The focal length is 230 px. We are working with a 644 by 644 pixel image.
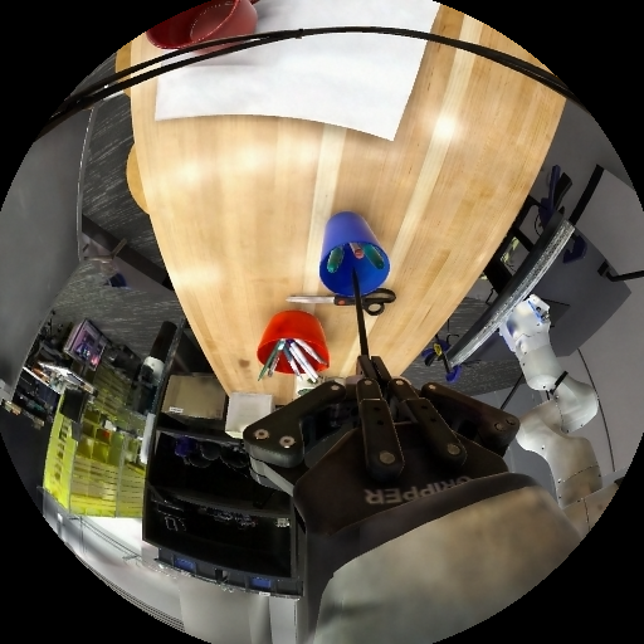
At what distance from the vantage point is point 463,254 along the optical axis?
34.5cm

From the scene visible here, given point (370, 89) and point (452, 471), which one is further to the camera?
point (370, 89)

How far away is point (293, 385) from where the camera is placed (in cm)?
74.5

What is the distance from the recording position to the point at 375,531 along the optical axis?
0.031 metres

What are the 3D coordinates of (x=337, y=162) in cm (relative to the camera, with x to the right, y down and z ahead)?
(1.9, -19.3, 23.9)

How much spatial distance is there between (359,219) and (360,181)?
0.168ft

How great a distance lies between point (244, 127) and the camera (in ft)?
0.641

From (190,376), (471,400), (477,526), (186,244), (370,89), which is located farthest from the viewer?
(190,376)

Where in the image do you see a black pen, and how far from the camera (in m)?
(360, 318), 0.198 m

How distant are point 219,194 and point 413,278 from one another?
34.1 centimetres

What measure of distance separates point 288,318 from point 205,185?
263 millimetres

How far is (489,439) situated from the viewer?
0.248ft

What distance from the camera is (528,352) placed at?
0.443 metres

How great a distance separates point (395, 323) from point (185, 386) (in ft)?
4.408

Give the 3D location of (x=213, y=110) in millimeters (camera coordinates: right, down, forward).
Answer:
(-122, -238, 166)

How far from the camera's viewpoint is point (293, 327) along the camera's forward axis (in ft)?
1.321

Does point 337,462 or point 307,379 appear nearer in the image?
point 337,462

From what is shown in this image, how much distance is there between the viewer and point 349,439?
8.1 cm
